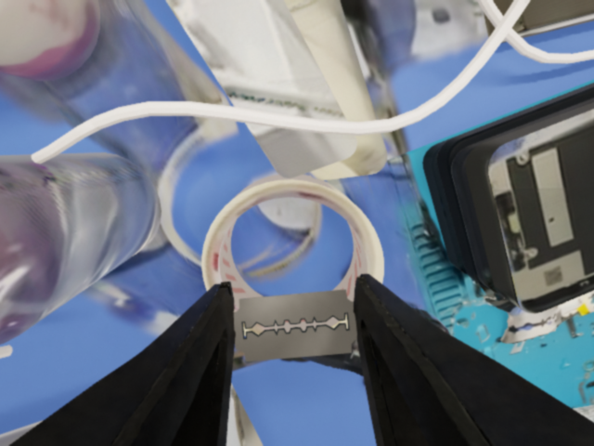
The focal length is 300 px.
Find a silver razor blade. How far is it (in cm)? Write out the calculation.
Location: (330, 302)
Edges: (292, 294), (297, 357)
Size in pixels = √((297 - 292)² + (357 - 294)²) = 63 px
Actual size ≈ 2.1 cm
Depth = focal length · actual size / size in pixels = 300 · 2.1 / 63 = 10.0 cm
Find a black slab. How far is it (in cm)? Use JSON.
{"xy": [430, 153], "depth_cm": 15.5}
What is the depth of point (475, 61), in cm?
8.8
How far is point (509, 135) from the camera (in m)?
0.12
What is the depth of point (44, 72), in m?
0.14
